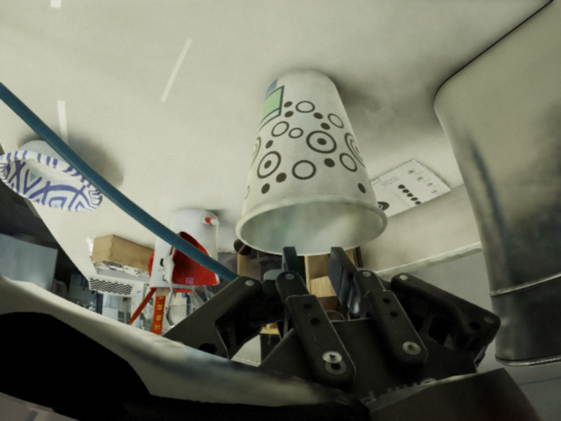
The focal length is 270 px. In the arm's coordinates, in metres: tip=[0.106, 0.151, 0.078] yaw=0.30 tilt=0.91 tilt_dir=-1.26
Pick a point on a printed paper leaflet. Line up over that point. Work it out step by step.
Printed paper leaflet: at (387, 189)
Spot straight below the gripper: (306, 198)
Error right in the image ≈ 0.142 m
Error up in the image ≈ -0.132 m (as if seen from straight overhead; perspective puts the point's pixel above the landing spot)
Image right, in the arm's axes = (cos(yaw), sin(yaw)) = (cos(0.30), sin(0.30)) = (0.955, 0.296)
Image up, in the arm's axes = (-sin(yaw), cos(yaw)) = (-0.296, 0.955)
Move = error right × image right + error up × image up = 0.142 × (0.955, 0.296) + (-0.132) × (-0.296, 0.955) = (0.175, -0.084) m
Target = tip + move = (0.106, 0.151) + (0.175, -0.084) = (0.281, 0.067) m
Length of the move = √(0.175² + (-0.084)²) = 0.194 m
Lined up already (within 0.02 m)? 0.194 ≥ 0.02, so no
